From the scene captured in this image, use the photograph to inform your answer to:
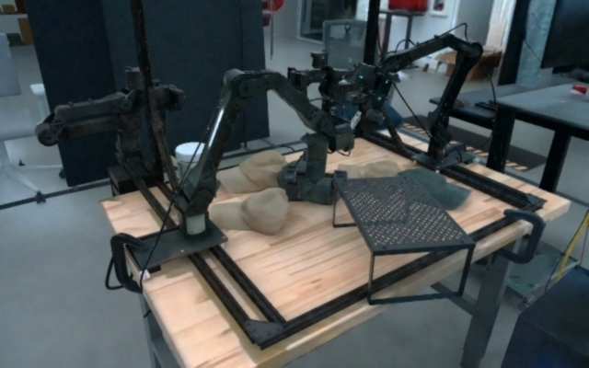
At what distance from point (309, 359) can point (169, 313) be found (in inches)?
41.84

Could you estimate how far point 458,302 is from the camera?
1671mm

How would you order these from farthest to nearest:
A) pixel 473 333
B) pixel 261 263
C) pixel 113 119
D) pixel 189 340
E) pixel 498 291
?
pixel 473 333
pixel 498 291
pixel 113 119
pixel 261 263
pixel 189 340

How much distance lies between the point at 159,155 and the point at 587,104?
1748 millimetres

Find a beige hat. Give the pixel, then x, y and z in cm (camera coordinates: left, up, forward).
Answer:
(265, 212), at (7.5, -7.5, 110.4)

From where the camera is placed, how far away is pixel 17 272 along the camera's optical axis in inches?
86.00

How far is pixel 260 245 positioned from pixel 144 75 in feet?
1.87

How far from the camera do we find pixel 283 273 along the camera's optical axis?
974mm

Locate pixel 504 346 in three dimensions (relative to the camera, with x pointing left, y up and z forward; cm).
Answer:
(-91.7, -70.9, 185.2)

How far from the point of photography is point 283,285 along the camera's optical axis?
3.075 feet

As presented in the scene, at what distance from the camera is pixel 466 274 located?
0.90 m

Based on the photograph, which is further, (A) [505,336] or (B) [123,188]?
(A) [505,336]

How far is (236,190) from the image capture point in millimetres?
1310

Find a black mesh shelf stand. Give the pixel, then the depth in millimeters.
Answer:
(394,249), 834 millimeters

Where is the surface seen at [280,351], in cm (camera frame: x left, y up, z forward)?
(2.6, -30.7, 77.5)

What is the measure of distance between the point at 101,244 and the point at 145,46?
163.2cm

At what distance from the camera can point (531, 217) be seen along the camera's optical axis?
114.8 cm

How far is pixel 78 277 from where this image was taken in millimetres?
2168

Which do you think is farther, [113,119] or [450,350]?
[450,350]
